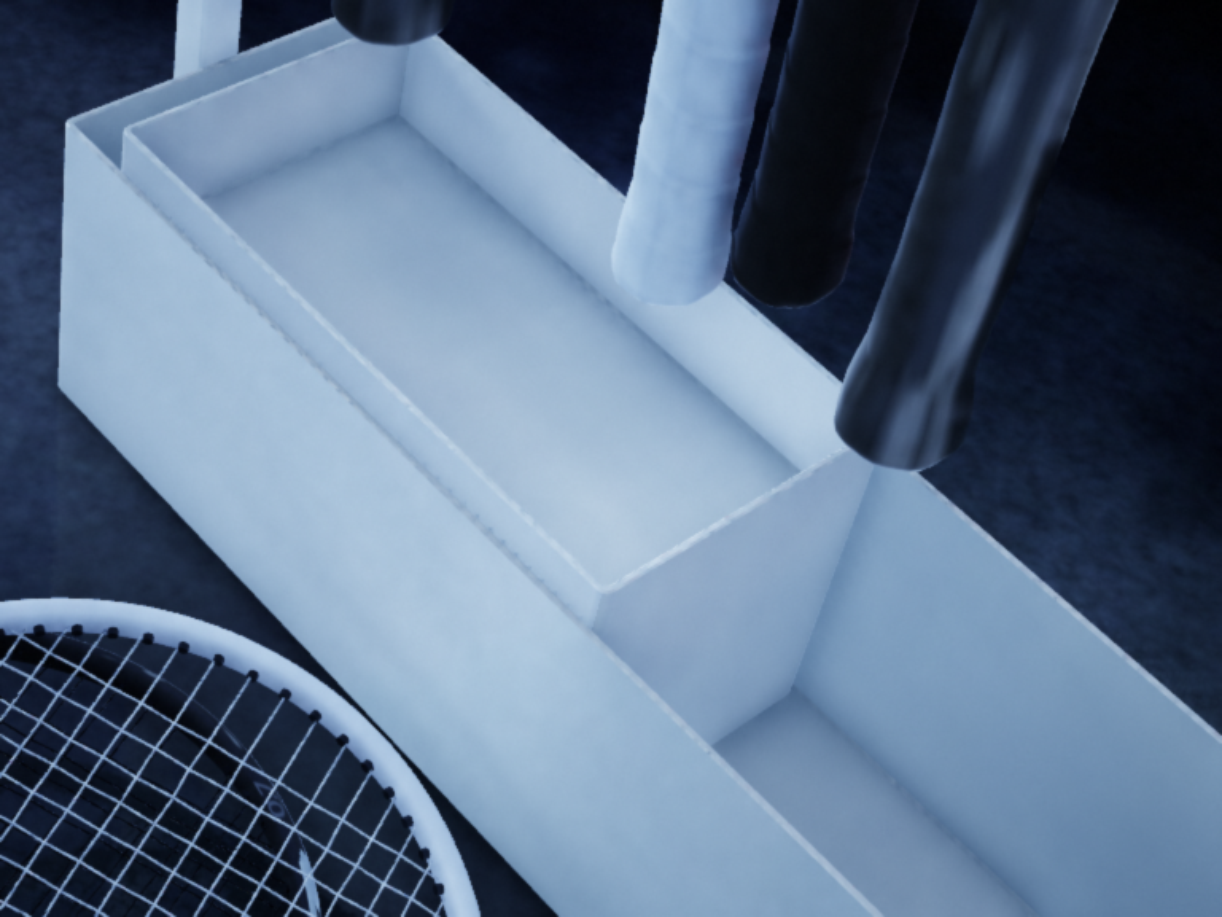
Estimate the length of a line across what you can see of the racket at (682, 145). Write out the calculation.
Physical span ≈ 2.4 cm
Edge pixels: (639, 137), (744, 158)
Apparent span = √((744 - 639)² + (158 - 137)²) = 107 px
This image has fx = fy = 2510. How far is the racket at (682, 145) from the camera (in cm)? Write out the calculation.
Distance = focal length × physical span / apparent span = 2510 × 2.4 / 107 = 56.3 cm
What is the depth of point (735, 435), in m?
0.64
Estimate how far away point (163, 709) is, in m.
0.61
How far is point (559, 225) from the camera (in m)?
0.67
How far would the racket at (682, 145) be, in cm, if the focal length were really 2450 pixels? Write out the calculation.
Distance = focal length × physical span / apparent span = 2450 × 2.4 / 107 = 55.0 cm
